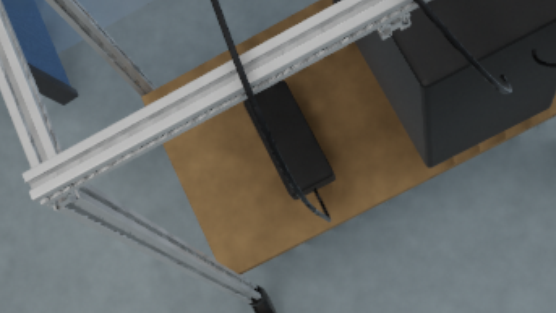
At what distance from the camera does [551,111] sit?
1.065m

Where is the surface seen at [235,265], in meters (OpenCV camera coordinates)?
(-0.052, 0.135, 1.082)

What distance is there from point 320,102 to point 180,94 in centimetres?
59.4

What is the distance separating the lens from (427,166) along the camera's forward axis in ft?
3.489

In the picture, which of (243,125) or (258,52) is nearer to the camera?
(258,52)

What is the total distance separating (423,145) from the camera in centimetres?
98.5

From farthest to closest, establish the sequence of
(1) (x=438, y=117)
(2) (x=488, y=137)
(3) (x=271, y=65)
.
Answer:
(2) (x=488, y=137) > (1) (x=438, y=117) > (3) (x=271, y=65)

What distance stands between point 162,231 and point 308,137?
34.6 centimetres

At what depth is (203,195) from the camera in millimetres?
1113

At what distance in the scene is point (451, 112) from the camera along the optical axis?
89.4cm

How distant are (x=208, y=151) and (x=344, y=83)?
0.194 metres

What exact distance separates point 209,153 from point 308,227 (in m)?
0.163

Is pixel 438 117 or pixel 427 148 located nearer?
pixel 438 117

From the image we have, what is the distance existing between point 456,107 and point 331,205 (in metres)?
0.249

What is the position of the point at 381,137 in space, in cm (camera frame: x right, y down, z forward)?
(12.7, -2.4, 109.3)

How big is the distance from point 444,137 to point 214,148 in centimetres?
30.7

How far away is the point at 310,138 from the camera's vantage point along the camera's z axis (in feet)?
3.507

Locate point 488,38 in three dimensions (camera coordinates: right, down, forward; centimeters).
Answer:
(18.3, -10.3, 78.7)

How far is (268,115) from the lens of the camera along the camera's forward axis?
108.6 centimetres

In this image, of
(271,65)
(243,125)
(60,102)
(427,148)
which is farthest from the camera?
(60,102)

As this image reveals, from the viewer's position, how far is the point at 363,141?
1095 mm

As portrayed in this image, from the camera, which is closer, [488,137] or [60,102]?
[488,137]

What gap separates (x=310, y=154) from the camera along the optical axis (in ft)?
3.490
